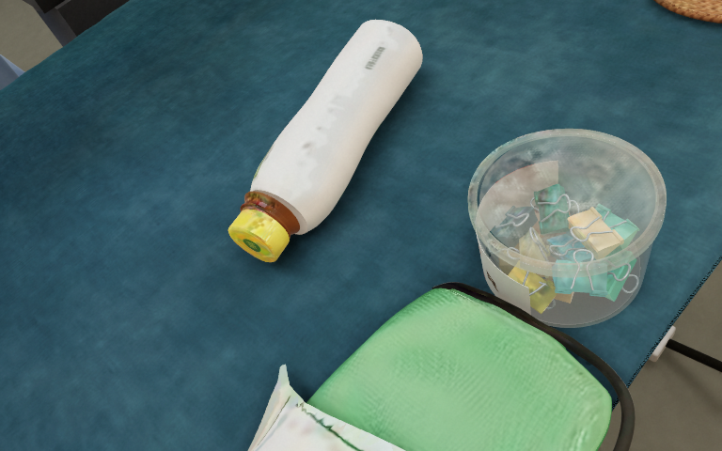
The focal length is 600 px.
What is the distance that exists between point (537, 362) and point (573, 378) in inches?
0.80

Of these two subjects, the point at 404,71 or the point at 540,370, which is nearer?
the point at 540,370

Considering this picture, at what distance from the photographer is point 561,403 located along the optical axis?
315 millimetres

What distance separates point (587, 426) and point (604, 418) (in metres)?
0.01

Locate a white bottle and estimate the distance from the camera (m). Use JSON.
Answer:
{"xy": [368, 83], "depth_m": 0.460}

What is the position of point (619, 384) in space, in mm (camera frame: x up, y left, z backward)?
(-86, -140, -322)

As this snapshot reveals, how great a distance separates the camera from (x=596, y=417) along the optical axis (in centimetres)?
30.8

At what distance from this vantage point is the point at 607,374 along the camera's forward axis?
1.074ft

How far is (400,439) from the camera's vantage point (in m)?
0.32

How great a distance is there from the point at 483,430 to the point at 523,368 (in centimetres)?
4.1

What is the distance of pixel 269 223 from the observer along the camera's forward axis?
1.332 feet

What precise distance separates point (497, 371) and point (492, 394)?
0.51 inches

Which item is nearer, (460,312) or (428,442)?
(428,442)

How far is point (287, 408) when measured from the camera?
1.099ft

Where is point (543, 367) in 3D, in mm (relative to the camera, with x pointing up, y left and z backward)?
(-78, -100, -326)

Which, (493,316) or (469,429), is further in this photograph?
(493,316)

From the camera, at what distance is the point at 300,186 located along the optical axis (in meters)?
0.41

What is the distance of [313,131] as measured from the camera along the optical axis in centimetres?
42.9
